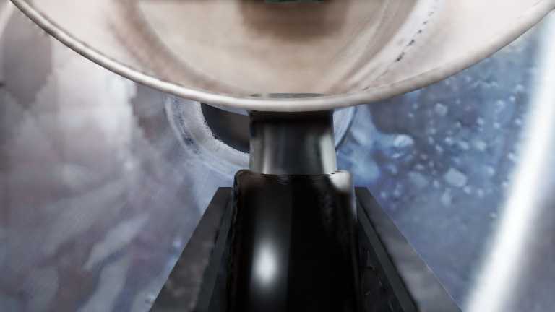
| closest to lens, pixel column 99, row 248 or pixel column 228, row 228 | pixel column 228, row 228 |
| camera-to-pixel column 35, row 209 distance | 0.147 m |
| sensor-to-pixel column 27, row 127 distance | 0.151 m |
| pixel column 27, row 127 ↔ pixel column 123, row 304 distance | 0.102 m |
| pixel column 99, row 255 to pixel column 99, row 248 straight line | 0.003 m |
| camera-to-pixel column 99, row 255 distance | 0.146 m |
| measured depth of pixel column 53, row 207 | 0.147 m |
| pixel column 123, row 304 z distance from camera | 0.143 m |
